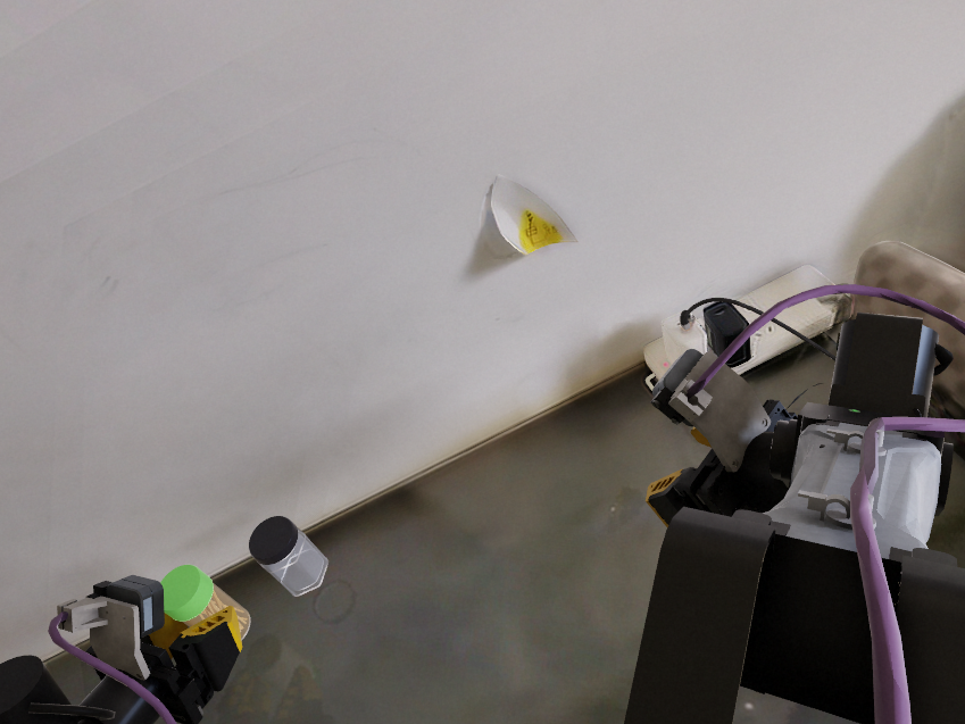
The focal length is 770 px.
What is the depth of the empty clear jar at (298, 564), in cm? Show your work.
Physical span ≈ 4.9 cm
Opposite edges: (279, 582), (317, 548)
Span in the image = √((317 − 279)² + (582 − 548)²) = 51 px
Depth = focal length × physical span ÷ span in the image = 770 × 4.9 ÷ 51 = 74.0 cm
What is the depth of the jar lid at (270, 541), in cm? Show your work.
Physical span ≈ 4.9 cm
Opposite edges: (254, 558), (292, 521)
Span in the image = √((292 − 254)² + (558 − 521)²) = 53 px
Depth = focal length × physical span ÷ span in the image = 770 × 4.9 ÷ 53 = 71.2 cm
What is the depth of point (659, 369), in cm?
81.6
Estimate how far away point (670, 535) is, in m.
0.238
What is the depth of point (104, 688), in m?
0.632
